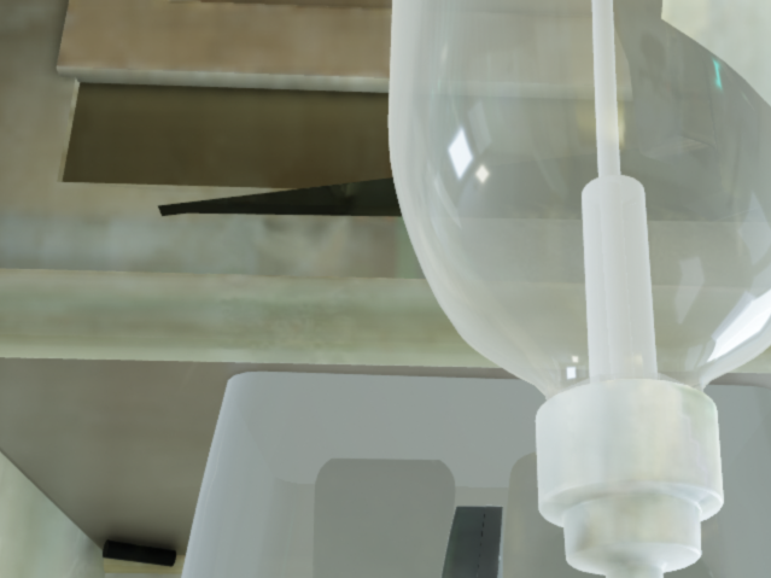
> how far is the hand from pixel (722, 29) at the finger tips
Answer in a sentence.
The gap from the gripper tips to pixel (722, 29) is around 3.1 inches.
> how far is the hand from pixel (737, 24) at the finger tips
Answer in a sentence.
The gap from the gripper tips to pixel (737, 24) is around 3.2 inches.
